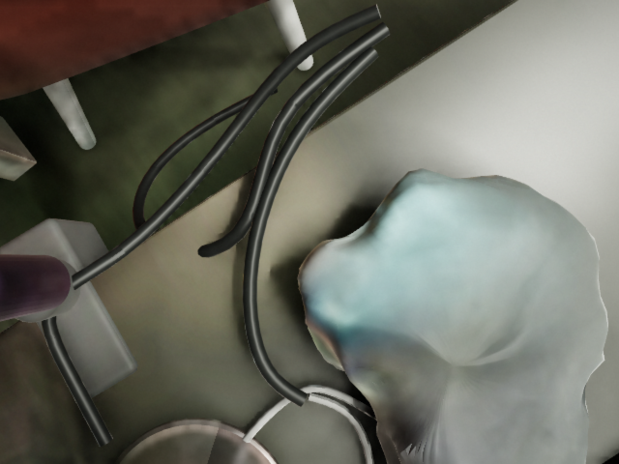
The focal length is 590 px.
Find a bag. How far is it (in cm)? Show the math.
Pixel: (425, 341)
Opposite edges: (304, 316), (607, 316)
Size in the image = 607 - 304 = 303 px
Physical size ~ 8.4 cm
Distance = focal length * physical size / size in the image = 590 * 8.4 / 303 = 16.4 cm
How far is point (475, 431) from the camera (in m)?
0.155
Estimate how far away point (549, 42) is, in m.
0.200
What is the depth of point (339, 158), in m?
0.202
